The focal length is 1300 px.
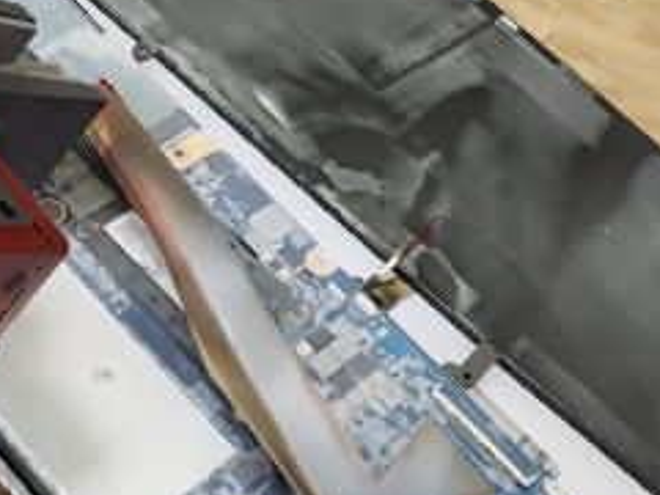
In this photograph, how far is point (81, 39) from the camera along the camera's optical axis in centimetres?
38.9

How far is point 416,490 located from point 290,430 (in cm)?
3.3

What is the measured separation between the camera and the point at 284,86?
398 millimetres

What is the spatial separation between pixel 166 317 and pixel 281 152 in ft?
0.223

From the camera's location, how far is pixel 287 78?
400mm

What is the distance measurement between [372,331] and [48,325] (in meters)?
0.087

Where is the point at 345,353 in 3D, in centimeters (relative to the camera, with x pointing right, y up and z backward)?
(0.4, -2.8, -35.2)

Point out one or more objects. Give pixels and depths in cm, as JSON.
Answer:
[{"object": "long grey strip", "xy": [213, 301], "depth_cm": 32.2}]

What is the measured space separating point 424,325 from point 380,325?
0.015m

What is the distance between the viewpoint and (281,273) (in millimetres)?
361

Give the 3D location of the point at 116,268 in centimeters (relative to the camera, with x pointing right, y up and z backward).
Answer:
(-5.7, -0.5, -34.8)

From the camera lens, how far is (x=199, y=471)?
0.320 m

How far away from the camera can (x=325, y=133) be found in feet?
1.286

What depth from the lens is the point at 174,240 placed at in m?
0.329

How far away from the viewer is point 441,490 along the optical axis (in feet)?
1.012
